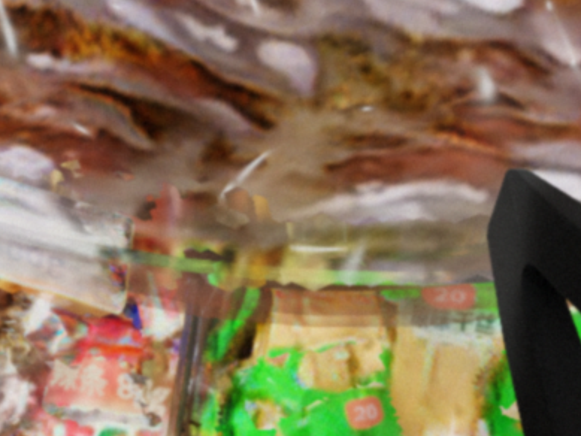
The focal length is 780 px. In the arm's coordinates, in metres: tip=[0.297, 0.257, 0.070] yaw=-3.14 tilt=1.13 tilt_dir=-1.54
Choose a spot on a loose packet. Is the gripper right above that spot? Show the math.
Loose packet: at (96, 381)
Where the gripper would land: (227, 289)
Error right in the picture ~ -0.062 m
Error up in the picture ~ 0.009 m, after correcting for the viewing angle (in raw pixels, the point is below the landing spot)
Picture right, in the arm's axes = (cos(yaw), sin(yaw)) = (cos(-3.14), sin(-3.14)) = (-1.000, -0.002)
Picture up, in the arm's axes = (-sin(yaw), cos(yaw)) = (0.002, -1.000)
Move = error right * picture right + error up * picture up = -0.062 * (-1.000, -0.002) + 0.009 * (0.002, -1.000) = (0.062, -0.009) m
Target = tip + move = (0.297, 0.257) + (0.062, -0.009) = (0.359, 0.248) m
Length of the move = sqrt(0.062**2 + (-0.009)**2) = 0.063 m
Lined up (within 0.02 m)? 0.063 >= 0.02, so no
